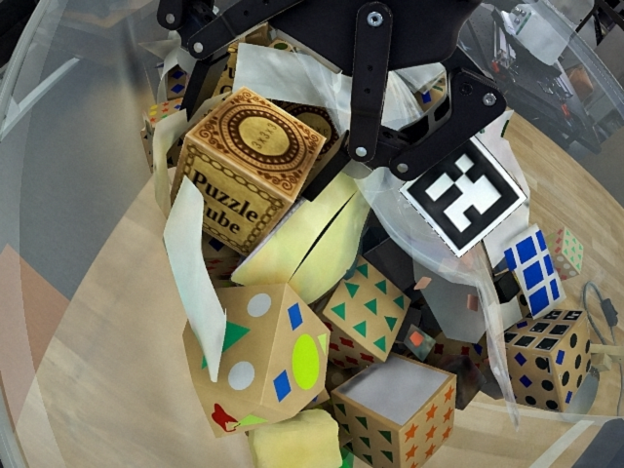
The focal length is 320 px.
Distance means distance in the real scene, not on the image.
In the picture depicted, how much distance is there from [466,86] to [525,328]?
189 mm

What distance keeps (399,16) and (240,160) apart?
0.088 meters

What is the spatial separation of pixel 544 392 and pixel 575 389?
3.1 cm

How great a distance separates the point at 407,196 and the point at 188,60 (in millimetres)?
138

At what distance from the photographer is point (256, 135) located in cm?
14.9

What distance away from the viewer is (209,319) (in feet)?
0.319

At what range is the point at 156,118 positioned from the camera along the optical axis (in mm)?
203

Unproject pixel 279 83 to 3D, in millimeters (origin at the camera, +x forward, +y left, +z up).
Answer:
(181, 20, 93)

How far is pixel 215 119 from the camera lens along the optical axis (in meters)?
0.140

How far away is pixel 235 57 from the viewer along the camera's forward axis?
188mm

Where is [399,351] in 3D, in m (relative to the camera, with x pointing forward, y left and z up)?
(0.238, -0.071, -0.095)

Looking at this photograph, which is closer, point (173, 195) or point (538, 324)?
point (173, 195)

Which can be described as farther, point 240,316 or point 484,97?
point 240,316

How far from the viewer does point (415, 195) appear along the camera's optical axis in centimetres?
17.7

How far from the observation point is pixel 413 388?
16.8 cm

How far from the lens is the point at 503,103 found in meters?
0.095

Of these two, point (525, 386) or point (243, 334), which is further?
point (525, 386)

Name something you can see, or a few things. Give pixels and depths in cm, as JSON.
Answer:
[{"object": "patterned cube", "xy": [554, 379], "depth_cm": 14.7}]
